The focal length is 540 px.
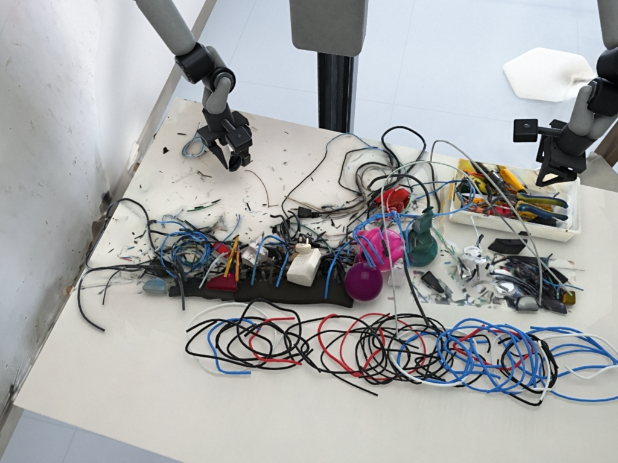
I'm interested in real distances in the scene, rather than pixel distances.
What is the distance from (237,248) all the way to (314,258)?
0.161 meters

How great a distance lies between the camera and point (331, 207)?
4.079 feet

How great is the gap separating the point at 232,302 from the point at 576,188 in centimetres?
79.4

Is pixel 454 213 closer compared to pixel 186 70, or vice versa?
pixel 186 70

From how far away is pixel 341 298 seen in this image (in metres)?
1.104

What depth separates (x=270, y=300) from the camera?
1123 mm

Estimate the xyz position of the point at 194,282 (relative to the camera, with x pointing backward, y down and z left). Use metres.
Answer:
(-1.138, 0.107, 0.240)

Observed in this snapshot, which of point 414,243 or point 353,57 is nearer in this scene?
point 414,243

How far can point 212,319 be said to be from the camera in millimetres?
1086

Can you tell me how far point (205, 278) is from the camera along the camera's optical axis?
1.125 meters

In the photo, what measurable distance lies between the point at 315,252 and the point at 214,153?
30.2 centimetres

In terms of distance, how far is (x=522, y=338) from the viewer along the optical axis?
1054 millimetres

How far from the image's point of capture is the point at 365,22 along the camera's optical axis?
4.062 ft

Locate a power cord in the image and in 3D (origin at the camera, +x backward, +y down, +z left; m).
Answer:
(304, 213), at (-1.227, -0.042, 0.010)

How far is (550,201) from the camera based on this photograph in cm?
118.5

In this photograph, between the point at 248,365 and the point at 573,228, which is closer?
the point at 248,365

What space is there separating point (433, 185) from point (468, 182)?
0.129 m

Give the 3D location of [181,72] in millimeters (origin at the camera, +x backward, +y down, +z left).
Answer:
(-1063, -313, 249)

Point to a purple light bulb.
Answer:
[359, 282]
